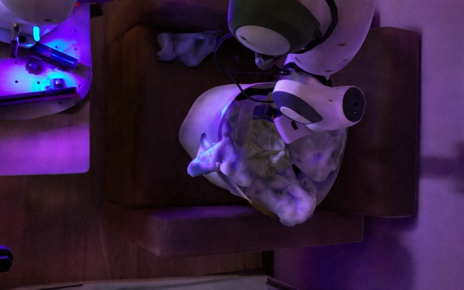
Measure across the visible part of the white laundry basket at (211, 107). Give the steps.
True size ≈ 23.0 cm
Edges: (189, 154), (224, 85)
Size in the image = √((224 - 189)² + (154 - 85)²) = 77 px
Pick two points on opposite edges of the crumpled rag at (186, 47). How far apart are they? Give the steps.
True size ≈ 10.1 cm
Edges: (186, 33), (188, 66)
Size in the image = √((188 - 186)² + (66 - 33)²) = 33 px
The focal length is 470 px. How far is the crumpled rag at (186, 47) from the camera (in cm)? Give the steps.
Distance from the camera = focal length · true size / size in the image = 470 · 10.1 / 33 = 143.8 cm
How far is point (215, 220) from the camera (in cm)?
126.0
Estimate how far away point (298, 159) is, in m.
1.317
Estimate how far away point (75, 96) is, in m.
1.002
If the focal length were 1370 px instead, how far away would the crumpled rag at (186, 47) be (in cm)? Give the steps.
Distance from the camera = focal length · true size / size in the image = 1370 · 10.1 / 33 = 419.3 cm
